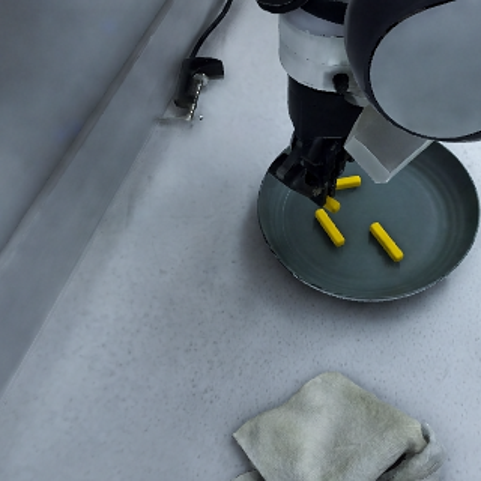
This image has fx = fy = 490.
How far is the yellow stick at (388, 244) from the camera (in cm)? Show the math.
Actual size ≈ 5.3 cm
Edge pixels: (372, 224), (400, 259)
Size in the image = √((400 - 372)² + (259 - 224)²) = 45 px
Distance from the camera = focal length · actual size / size in the image = 490 · 5.3 / 45 = 57.7 cm
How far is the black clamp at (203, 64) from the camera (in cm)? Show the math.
Actual size ≈ 5.9 cm
Edge pixels: (189, 58), (223, 74)
Size in the image = √((223 - 189)² + (74 - 58)²) = 38 px
Distance from the camera = focal length · actual size / size in the image = 490 · 5.9 / 38 = 76.1 cm
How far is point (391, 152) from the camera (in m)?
0.322
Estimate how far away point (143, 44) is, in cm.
64.9
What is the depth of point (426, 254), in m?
0.549
